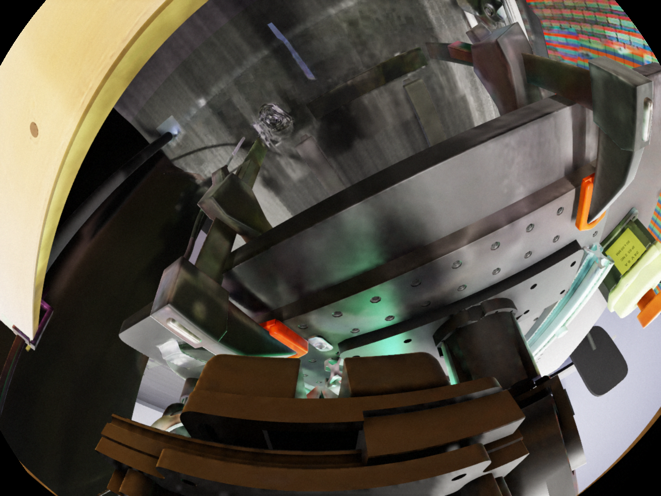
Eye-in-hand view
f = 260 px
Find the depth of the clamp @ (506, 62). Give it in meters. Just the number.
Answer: 0.104
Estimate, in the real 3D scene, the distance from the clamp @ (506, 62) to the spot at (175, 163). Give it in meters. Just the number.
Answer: 1.119
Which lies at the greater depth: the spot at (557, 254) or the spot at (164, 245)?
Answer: spot at (164, 245)
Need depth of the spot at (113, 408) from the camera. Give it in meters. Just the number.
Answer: 0.342
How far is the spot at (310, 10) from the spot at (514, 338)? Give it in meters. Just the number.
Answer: 0.954
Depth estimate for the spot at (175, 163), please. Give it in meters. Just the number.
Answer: 0.902
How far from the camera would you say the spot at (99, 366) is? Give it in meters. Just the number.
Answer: 0.373
